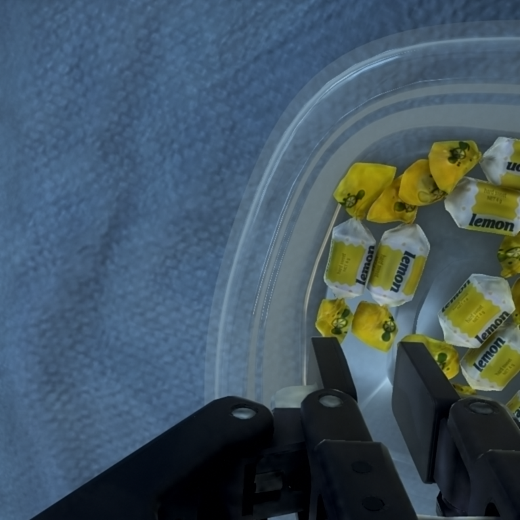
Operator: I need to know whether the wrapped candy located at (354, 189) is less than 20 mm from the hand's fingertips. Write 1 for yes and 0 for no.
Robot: 0
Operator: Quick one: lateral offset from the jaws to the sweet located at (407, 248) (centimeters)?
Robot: 1.6 cm right.
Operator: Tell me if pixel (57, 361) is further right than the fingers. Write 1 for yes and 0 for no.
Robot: 0
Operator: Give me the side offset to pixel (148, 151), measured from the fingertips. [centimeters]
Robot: 6.8 cm left.
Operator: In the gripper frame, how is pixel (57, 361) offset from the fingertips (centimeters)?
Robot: 10.7 cm left / 2.2 cm down / 5.4 cm forward.
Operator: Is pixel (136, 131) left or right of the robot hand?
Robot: Left.
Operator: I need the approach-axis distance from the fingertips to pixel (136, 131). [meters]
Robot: 0.051 m.
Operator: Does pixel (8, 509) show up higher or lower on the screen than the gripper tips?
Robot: Lower.
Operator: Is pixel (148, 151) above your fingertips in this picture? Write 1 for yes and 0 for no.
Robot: 1.
